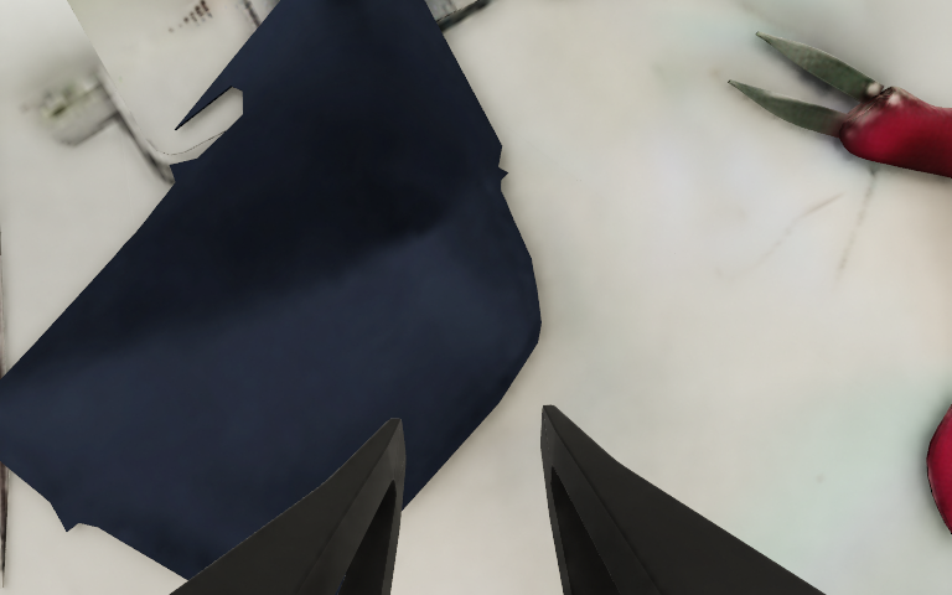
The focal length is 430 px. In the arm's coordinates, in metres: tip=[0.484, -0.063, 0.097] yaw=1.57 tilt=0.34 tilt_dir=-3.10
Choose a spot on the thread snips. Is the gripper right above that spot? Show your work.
Thread snips: at (890, 120)
Where the gripper would land: (475, 362)
Offset right in the picture ≈ 0.163 m
Offset up in the picture ≈ 0.092 m
Picture right, in the arm's axes = (cos(yaw), sin(yaw)) = (cos(1.57), sin(1.57)) = (0.001, 1.000)
Picture up, in the arm's axes = (-sin(yaw), cos(yaw)) = (-1.000, 0.001)
Move = offset right × picture right + offset up × picture up = 0.163 × (0.001, 1.000) + 0.092 × (-1.000, 0.001) = (-0.092, 0.163) m
Goal = tip + move = (0.484, -0.063) + (-0.092, 0.163) = (0.392, 0.100) m
Distance to move = √((-0.092)² + 0.163²) = 0.187 m
Lined up (within 0.02 m)? 0.187 ≥ 0.02, so no
